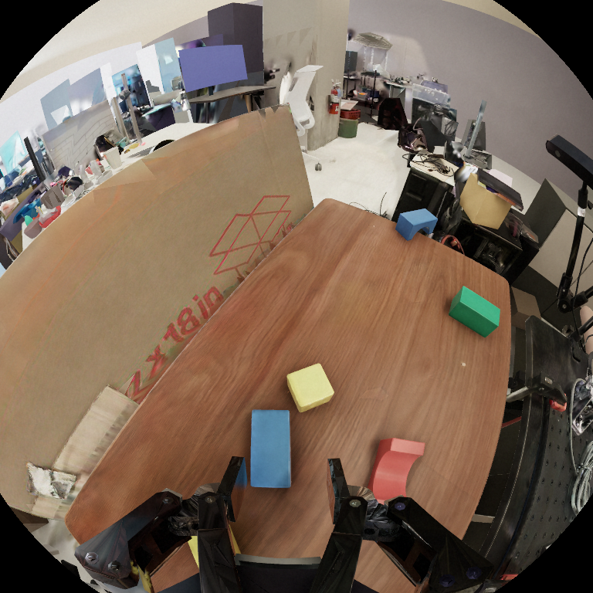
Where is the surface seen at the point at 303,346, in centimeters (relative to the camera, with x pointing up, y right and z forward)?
(-4.8, 0.6, 23.1)

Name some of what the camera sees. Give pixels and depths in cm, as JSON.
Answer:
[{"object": "black computer", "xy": [428, 187], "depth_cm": 98.4}, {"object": "blue rectangular block", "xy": [269, 448], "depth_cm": 15.1}, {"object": "tan box", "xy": [493, 215], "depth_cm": 80.5}, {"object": "white chair", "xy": [294, 86], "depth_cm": 129.8}, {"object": "small yellow block", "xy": [310, 379], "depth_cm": 18.2}, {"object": "blue arch block", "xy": [409, 218], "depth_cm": 30.8}]

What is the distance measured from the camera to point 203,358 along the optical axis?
22.1 cm

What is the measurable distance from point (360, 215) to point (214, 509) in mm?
380

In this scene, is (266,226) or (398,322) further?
(266,226)

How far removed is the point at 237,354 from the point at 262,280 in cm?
9.2

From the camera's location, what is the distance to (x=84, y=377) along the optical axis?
0.152 meters

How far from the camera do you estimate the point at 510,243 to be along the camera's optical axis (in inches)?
32.00

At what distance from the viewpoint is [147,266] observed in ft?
0.626

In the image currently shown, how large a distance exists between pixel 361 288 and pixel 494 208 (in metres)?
1.012

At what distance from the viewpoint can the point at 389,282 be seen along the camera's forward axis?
0.278m

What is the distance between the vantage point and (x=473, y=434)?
17.0 centimetres

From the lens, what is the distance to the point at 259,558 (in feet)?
0.159

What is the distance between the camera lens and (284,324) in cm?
24.5

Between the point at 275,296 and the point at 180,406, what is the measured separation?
0.150 meters

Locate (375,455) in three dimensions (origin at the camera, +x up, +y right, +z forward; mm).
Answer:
(-134, 67, 170)

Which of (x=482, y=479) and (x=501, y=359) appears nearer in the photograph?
(x=482, y=479)

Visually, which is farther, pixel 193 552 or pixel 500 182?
pixel 500 182
